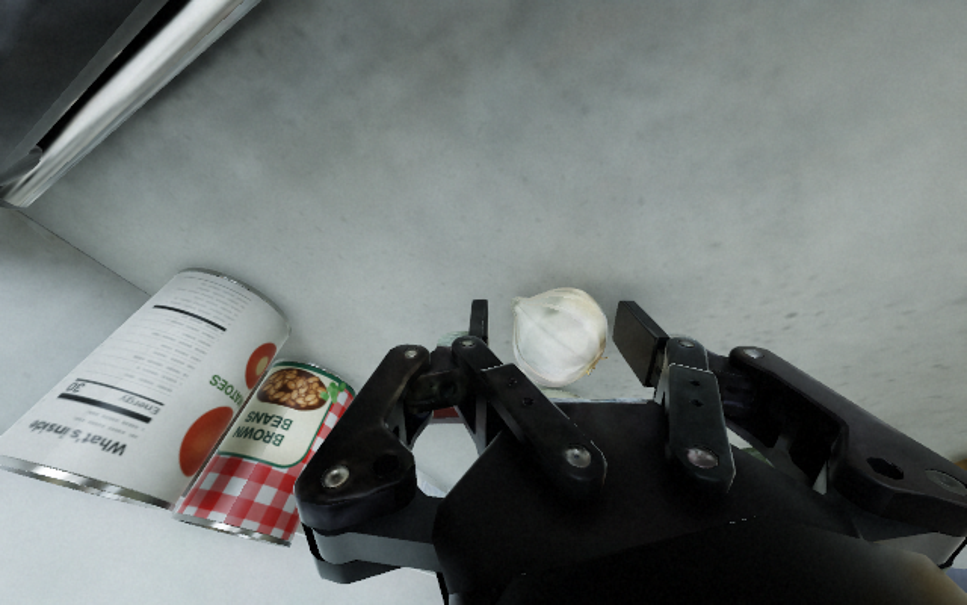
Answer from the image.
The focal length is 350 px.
For the white can @ (x=159, y=378) versus the small garlic bulb, closer to the camera is the small garlic bulb.
The real-world width of the small garlic bulb is close to 4cm.
